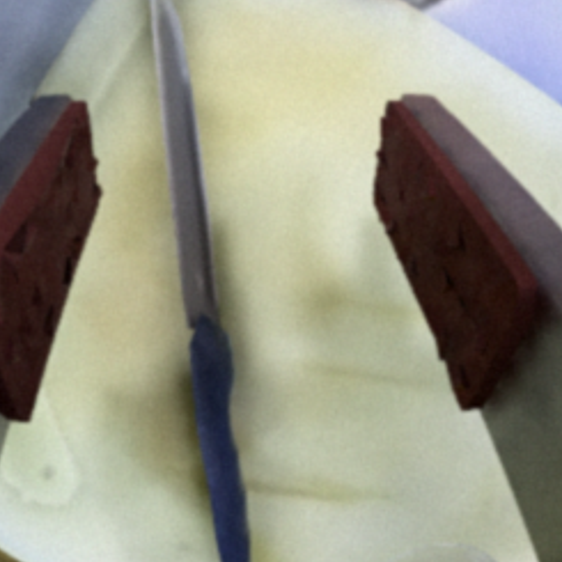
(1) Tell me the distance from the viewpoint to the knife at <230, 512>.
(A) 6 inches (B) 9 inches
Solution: (A) 6 inches
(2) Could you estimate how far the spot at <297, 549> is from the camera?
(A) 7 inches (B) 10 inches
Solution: (A) 7 inches
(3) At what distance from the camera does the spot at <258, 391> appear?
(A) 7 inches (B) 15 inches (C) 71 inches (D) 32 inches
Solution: (A) 7 inches
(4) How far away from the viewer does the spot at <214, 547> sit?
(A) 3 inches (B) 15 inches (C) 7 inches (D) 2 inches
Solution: (C) 7 inches
